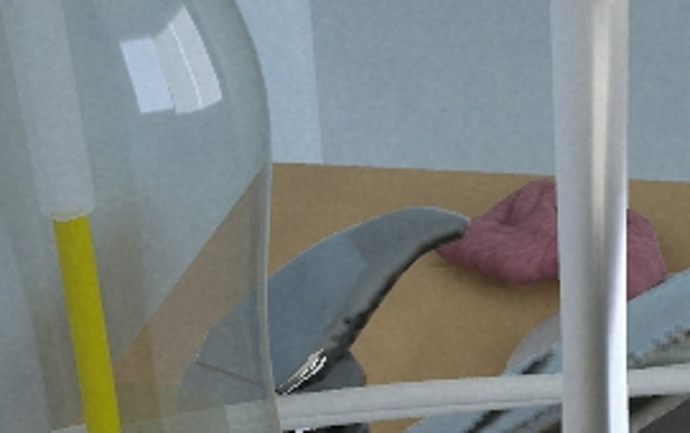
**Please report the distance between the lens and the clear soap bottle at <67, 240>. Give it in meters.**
0.216m

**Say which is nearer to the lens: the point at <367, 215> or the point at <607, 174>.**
the point at <607, 174>

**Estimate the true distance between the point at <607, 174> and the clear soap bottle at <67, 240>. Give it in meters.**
0.149m

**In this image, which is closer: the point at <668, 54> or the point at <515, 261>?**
the point at <515, 261>

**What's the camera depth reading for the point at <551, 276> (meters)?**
0.561m

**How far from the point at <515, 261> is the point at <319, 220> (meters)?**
0.107m

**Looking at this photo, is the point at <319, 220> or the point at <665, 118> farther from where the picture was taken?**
the point at <665, 118>

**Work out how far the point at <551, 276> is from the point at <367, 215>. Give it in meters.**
0.098m

